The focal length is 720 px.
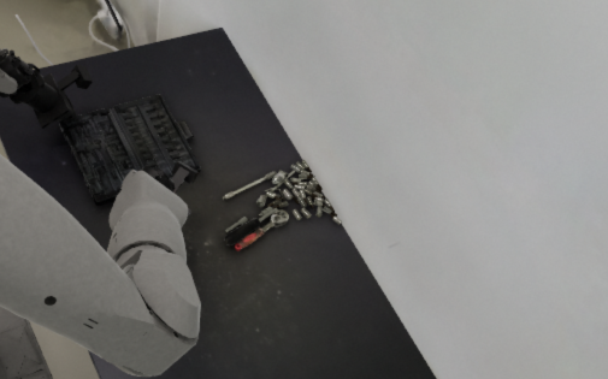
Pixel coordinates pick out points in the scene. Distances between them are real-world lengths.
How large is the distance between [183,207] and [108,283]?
1.354 feet

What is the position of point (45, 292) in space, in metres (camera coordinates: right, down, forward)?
(-0.239, 0.096, 0.655)

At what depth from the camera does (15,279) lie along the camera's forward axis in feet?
2.096

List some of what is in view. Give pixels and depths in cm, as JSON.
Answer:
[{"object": "black handled driver", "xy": [237, 234], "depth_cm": 147.7}, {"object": "red handled ratchet", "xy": [283, 215], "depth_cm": 153.5}]

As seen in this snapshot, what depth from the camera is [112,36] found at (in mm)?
2630

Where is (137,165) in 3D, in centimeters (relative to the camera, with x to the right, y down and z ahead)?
(-35.5, -5.1, 151.7)

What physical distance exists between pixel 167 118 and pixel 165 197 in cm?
57.6

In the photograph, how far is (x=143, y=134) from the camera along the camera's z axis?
1.581 meters

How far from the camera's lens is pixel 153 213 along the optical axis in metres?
0.980

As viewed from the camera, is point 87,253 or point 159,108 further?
point 159,108

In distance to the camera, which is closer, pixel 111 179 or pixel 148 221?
pixel 148 221

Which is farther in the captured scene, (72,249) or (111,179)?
(111,179)

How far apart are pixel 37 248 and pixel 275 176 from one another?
0.968 m

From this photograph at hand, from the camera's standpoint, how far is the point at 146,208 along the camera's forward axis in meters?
0.997

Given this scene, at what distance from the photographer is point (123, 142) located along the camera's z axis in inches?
60.67

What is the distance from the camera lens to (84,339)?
2.310ft

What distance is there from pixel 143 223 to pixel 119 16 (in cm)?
197.7

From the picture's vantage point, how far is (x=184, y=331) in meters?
0.776
